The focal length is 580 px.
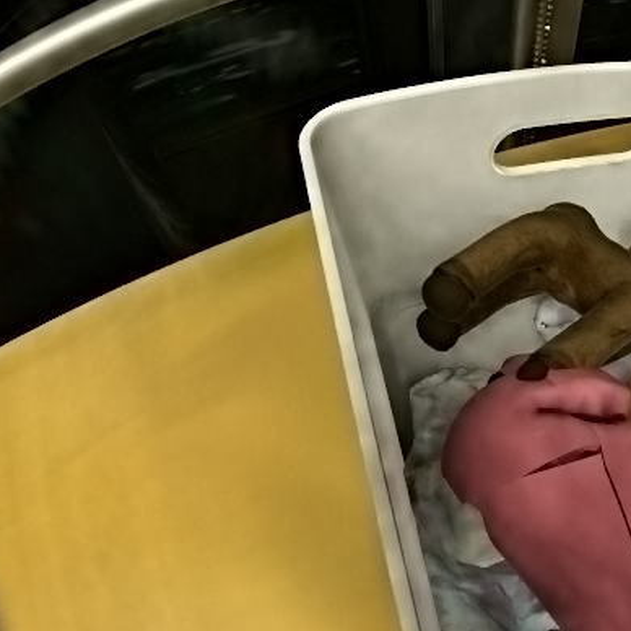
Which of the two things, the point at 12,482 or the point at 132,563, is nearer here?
the point at 132,563

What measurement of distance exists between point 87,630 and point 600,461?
318 millimetres

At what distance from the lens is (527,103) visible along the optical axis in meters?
0.261

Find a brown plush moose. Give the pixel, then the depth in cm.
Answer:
(597, 274), 28.3 cm

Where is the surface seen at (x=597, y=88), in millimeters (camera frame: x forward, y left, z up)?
(254, -137, 121)

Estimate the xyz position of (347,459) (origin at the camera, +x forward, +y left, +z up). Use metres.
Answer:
(0.334, -0.019, -0.085)

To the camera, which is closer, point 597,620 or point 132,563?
point 597,620

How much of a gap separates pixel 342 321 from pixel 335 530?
170mm

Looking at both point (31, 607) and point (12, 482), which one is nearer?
point (31, 607)

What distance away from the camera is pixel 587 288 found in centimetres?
28.5

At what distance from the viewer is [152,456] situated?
1.185 ft

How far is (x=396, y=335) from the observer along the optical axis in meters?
0.364

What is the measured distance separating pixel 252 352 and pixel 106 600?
190 mm

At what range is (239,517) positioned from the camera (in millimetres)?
329

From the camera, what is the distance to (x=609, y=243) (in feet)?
0.955

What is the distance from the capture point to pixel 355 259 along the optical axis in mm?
329

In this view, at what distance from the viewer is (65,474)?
368mm

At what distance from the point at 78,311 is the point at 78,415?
91 mm
